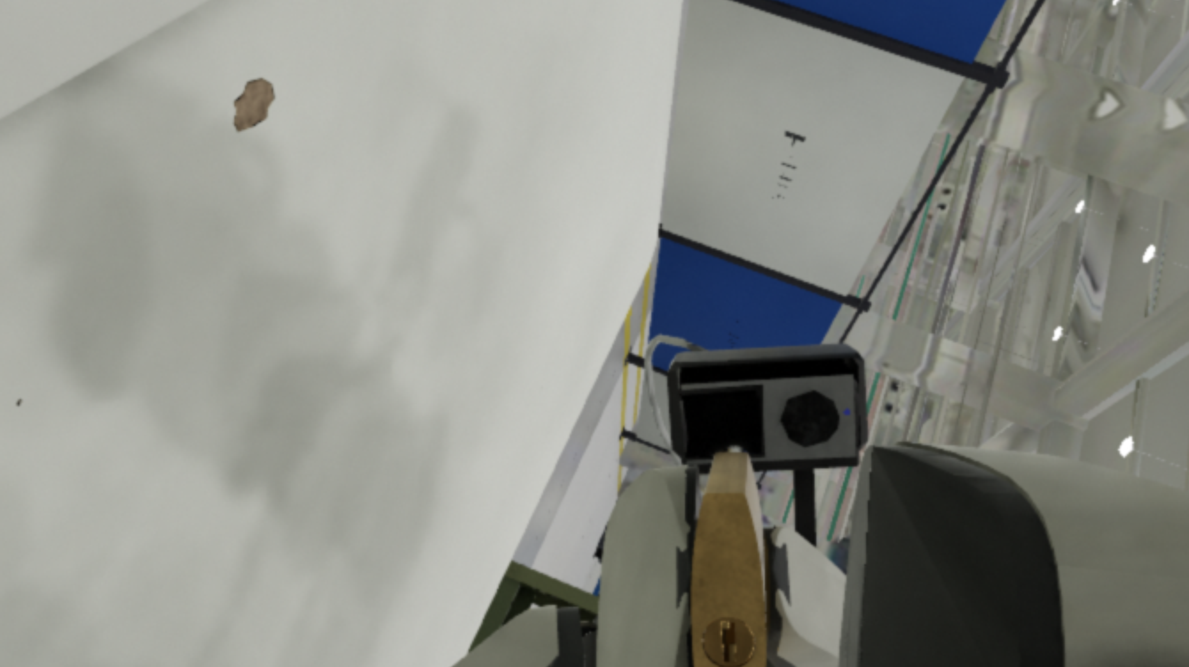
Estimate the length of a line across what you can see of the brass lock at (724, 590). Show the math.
Actual size ≈ 1.2 cm
Opposite edges: (690, 591), (764, 589)
Apparent size = √((764 - 690)² + (591 - 589)²) = 74 px
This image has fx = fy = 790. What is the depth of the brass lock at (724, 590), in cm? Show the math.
Distance from the camera = focal length × actual size / apparent size = 790 × 1.2 / 74 = 12.8 cm
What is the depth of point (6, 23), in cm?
12.3
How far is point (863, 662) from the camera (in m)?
0.07
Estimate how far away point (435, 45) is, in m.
0.26
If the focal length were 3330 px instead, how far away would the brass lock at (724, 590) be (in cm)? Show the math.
Distance from the camera = focal length × actual size / apparent size = 3330 × 1.2 / 74 = 54.0 cm
